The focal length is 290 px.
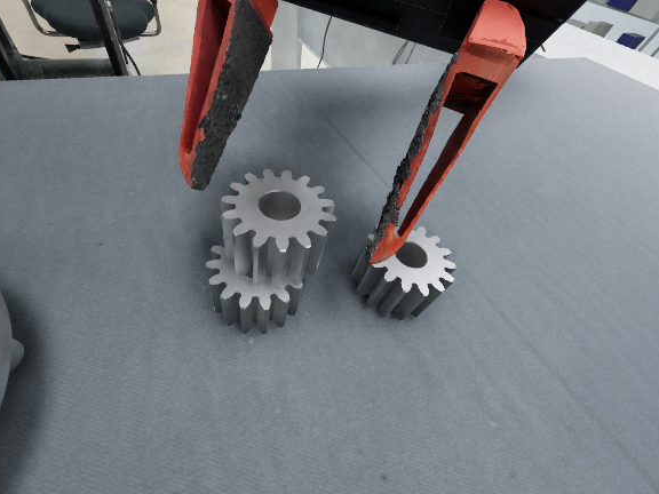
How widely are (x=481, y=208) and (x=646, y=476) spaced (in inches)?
5.79

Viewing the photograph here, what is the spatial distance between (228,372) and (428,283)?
0.091 metres

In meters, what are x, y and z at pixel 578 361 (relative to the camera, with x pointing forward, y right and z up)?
(0.153, 0.118, -0.056)

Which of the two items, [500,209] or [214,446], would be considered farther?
[500,209]

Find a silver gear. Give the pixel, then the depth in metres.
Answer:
(262, 217), 0.098 metres

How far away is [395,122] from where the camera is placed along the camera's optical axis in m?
0.270

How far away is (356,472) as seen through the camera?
0.337 feet

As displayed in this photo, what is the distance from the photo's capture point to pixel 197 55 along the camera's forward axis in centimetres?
8.8

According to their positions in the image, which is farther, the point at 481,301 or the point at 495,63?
the point at 481,301

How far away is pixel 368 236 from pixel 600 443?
126 millimetres

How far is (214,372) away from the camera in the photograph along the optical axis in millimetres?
110

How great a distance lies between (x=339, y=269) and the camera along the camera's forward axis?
6.11 inches

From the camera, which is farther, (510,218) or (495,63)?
(510,218)

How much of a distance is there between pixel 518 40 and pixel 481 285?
0.125 metres

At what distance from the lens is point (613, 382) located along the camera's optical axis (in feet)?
0.493

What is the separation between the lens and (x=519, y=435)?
125 millimetres

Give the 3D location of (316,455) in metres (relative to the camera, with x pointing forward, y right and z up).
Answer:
(0.103, -0.006, -0.075)

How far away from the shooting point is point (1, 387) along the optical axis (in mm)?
70
